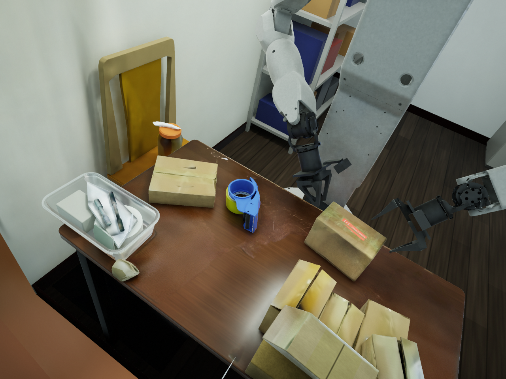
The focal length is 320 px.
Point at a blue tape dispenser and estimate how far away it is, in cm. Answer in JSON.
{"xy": [251, 214], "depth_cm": 88.2}
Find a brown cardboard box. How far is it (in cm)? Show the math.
Position in the image: (335, 237)
Opposite edges: (316, 218), (371, 261)
Apparent span = sqrt((371 - 316)**2 + (261 - 218)**2) = 70 px
Real span ~ 17.2 cm
Depth = focal length * real span / apparent span = 320 * 17.2 / 70 = 78.6 cm
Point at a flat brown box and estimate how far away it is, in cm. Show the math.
Position in the image: (193, 185)
Opposite edges: (151, 178), (216, 183)
Apparent span = sqrt((216 - 151)**2 + (183 - 178)**2) = 65 px
Real span ~ 18.7 cm
Depth = focal length * real span / apparent span = 320 * 18.7 / 65 = 92.1 cm
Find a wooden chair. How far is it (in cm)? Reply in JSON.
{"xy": [140, 117], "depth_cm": 136.5}
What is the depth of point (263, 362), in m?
0.632
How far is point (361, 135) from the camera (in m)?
0.923
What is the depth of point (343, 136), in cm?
95.5
